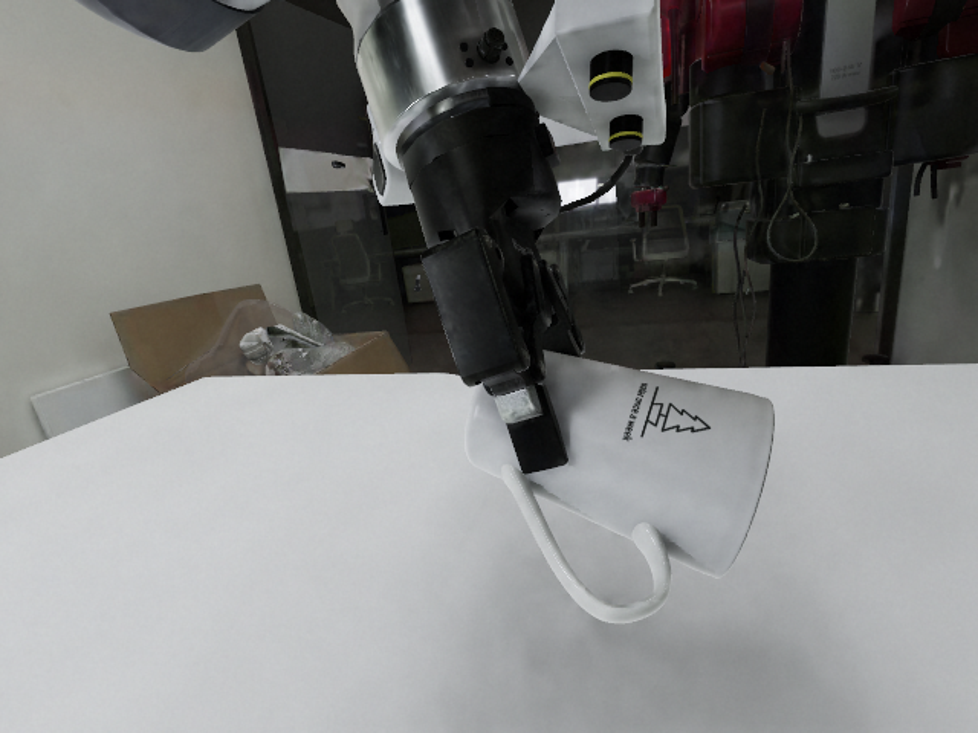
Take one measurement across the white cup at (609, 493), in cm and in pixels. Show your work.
Actual size ~ 12.4 cm
Edge pixels: (473, 464), (751, 523)
Size in pixels = sqrt((751 - 473)**2 + (523 - 464)**2) = 284 px
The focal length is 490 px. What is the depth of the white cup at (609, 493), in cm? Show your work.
Depth = focal length * actual size / size in pixels = 490 * 12.4 / 284 = 21.4 cm
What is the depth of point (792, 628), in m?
0.251
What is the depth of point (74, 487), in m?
0.510
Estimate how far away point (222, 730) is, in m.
0.233
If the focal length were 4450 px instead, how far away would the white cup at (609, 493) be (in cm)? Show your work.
Depth = focal length * actual size / size in pixels = 4450 * 12.4 / 284 = 194.3 cm
